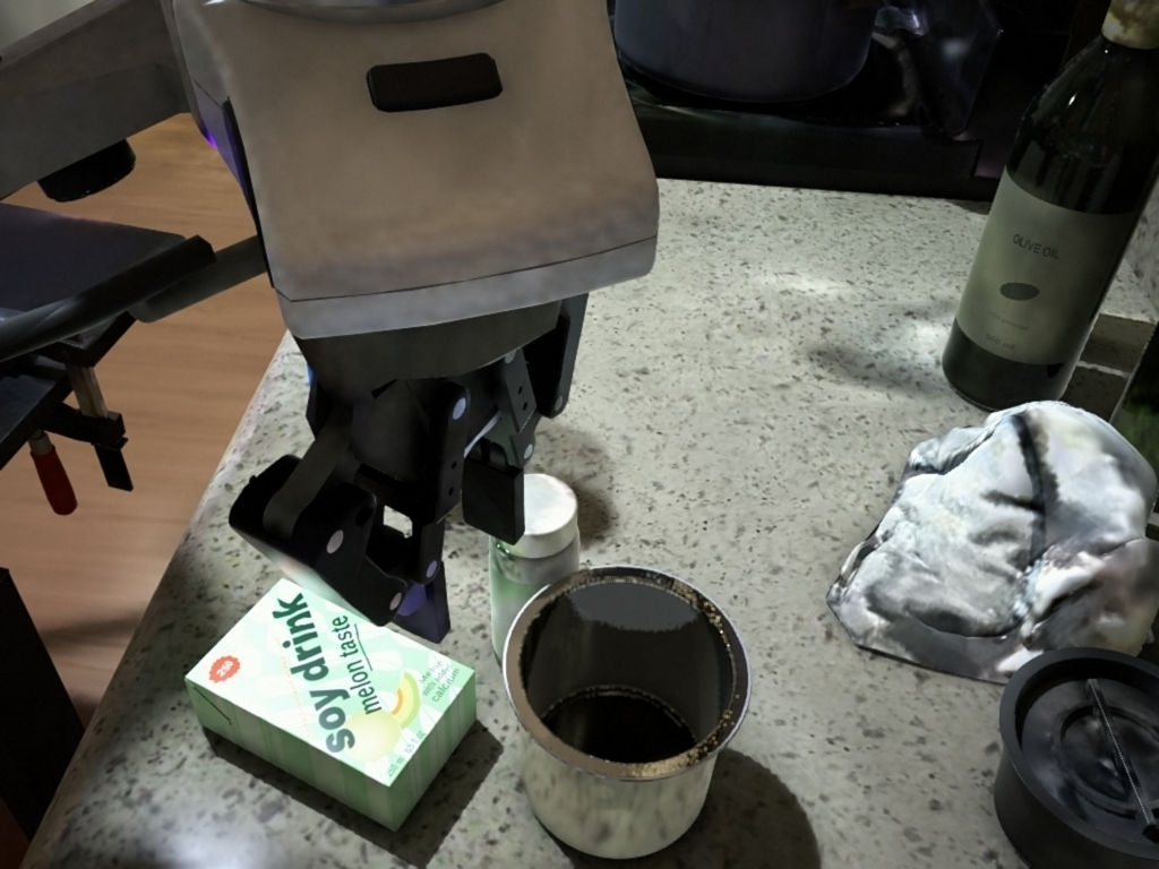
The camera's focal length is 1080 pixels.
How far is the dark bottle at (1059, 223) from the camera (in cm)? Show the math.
Physical size ≈ 7.8 cm
Endpoints: (993, 200), (1128, 247)
Apparent size = √((1128 − 993)² + (247 − 200)²) = 143 px
Depth = focal length × physical size / apparent size = 1080 × 7.8 / 143 = 58.9 cm
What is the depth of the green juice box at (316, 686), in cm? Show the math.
Physical size ≈ 11.5 cm
Endpoints: (225, 636), (448, 758)
Apparent size = √((448 − 225)² + (758 − 636)²) = 254 px
Depth = focal length × physical size / apparent size = 1080 × 11.5 / 254 = 48.9 cm
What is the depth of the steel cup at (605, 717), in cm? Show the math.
Physical size ≈ 11.9 cm
Endpoints: (551, 832), (673, 576)
Apparent size = √((673 − 551)² + (832 − 576)²) = 284 px
Depth = focal length × physical size / apparent size = 1080 × 11.9 / 284 = 45.3 cm
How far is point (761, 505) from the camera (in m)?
0.621
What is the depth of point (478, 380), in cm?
29.9
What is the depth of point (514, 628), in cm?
44.5
